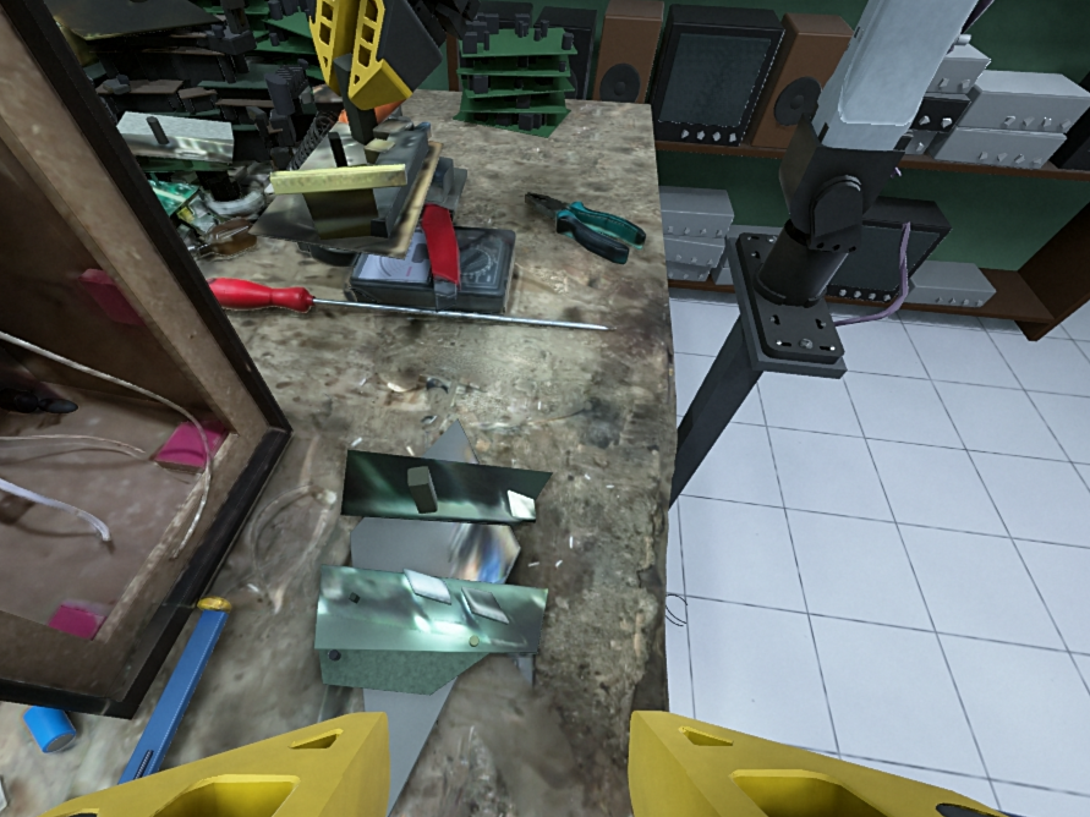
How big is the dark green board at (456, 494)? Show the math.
Real size: about 14.3 cm
Edges: (343, 482), (534, 503)
Apparent size = sqrt((534 - 343)^2 + (503 - 482)^2) = 192 px
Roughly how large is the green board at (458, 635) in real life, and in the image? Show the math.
Real size: about 13.9 cm
Edges: (316, 621), (539, 644)
Apparent size = sqrt((539 - 316)^2 + (644 - 621)^2) = 224 px
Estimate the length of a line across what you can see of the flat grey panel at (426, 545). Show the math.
Real size: about 11.8 cm
Edges: (349, 537), (517, 556)
Apparent size = sqrt((517 - 349)^2 + (556 - 537)^2) = 169 px
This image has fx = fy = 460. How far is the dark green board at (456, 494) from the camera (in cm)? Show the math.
Depth = focal length * real size / apparent size = 460 * 14.3 / 192 = 34.3 cm
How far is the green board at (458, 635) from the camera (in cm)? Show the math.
Depth = focal length * real size / apparent size = 460 * 13.9 / 224 = 28.5 cm
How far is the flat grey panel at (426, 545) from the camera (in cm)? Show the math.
Depth = focal length * real size / apparent size = 460 * 11.8 / 169 = 32.1 cm
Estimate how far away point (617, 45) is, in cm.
120.2
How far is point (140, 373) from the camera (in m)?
0.344
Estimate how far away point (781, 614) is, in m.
1.146
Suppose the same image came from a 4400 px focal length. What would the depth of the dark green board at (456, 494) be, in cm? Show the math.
Depth = focal length * real size / apparent size = 4400 * 14.3 / 192 = 327.7 cm
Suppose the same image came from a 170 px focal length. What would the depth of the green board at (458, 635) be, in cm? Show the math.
Depth = focal length * real size / apparent size = 170 * 13.9 / 224 = 10.5 cm
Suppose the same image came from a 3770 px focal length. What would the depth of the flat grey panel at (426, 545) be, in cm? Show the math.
Depth = focal length * real size / apparent size = 3770 * 11.8 / 169 = 263.2 cm
